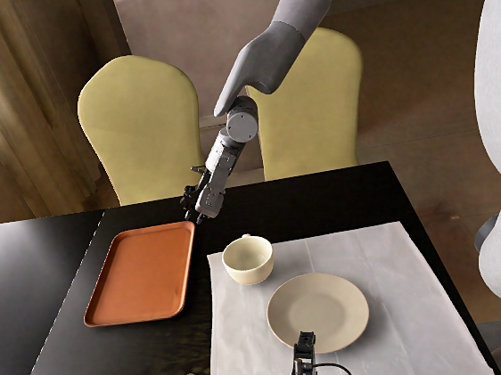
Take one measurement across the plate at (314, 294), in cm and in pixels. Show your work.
Physical size ≈ 17.5 cm
Edge pixels: (268, 302), (367, 322)
Size in the image = √((367 − 268)² + (322 − 302)²) = 101 px
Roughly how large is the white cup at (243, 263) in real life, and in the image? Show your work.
Physical size ≈ 10.2 cm
Edge pixels: (228, 273), (272, 245)
Size in the image = √((272 − 228)² + (273 − 245)²) = 52 px
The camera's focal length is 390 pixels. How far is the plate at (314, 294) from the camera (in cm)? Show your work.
Distance = focal length × physical size / size in the image = 390 × 17.5 / 101 = 67.6 cm
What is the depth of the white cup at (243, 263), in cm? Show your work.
Distance = focal length × physical size / size in the image = 390 × 10.2 / 52 = 76.5 cm
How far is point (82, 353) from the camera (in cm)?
77.3
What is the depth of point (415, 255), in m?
0.76
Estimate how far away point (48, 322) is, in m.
0.86
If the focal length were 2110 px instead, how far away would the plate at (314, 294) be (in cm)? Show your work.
Distance = focal length × physical size / size in the image = 2110 × 17.5 / 101 = 365.6 cm
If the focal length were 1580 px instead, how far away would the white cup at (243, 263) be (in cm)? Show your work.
Distance = focal length × physical size / size in the image = 1580 × 10.2 / 52 = 309.9 cm
